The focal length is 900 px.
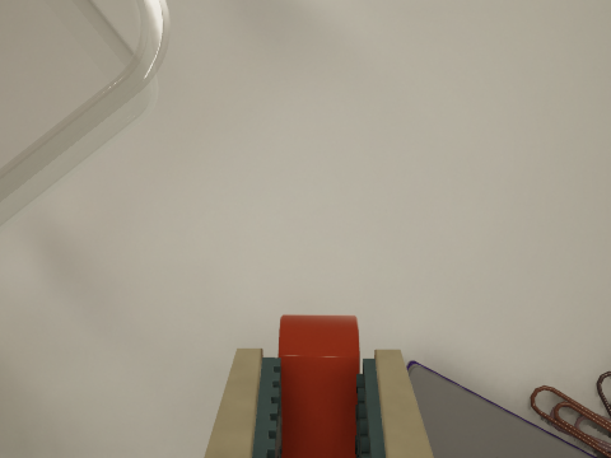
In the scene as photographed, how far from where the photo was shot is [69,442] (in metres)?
0.242

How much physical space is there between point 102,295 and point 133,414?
0.033 meters

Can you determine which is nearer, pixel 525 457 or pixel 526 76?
pixel 525 457

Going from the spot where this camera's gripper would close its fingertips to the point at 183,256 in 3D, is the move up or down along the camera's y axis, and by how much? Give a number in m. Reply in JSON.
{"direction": "up", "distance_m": 0.023}

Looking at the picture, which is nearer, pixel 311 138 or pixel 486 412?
pixel 486 412

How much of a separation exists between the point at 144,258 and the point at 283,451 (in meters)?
0.107

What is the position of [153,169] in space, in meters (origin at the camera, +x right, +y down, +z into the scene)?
(-0.042, -0.016, 0.248)

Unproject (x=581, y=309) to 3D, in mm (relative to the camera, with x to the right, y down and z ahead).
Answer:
(74, 22, 241)

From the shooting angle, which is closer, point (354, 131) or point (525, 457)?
point (525, 457)

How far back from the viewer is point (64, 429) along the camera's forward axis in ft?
0.794

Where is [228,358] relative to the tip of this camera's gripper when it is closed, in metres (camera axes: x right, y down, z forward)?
(-0.023, 0.005, 0.094)

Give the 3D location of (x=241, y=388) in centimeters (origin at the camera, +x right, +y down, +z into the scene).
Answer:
(-1.0, 2.4, 13.6)

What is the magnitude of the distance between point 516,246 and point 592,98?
46 mm

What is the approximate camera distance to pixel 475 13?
24.9cm

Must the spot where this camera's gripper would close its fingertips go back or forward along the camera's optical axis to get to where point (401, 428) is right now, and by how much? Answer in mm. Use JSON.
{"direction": "back", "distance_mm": 21}

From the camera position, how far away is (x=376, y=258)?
9.60 inches

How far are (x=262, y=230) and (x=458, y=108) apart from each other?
0.063 metres

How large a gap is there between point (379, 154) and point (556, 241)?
53mm

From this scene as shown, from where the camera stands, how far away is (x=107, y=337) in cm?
24.4

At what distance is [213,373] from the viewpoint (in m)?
0.242

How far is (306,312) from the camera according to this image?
0.797ft

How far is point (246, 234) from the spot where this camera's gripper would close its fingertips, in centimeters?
10.3

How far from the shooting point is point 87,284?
246 mm

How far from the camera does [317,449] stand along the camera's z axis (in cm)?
15.0
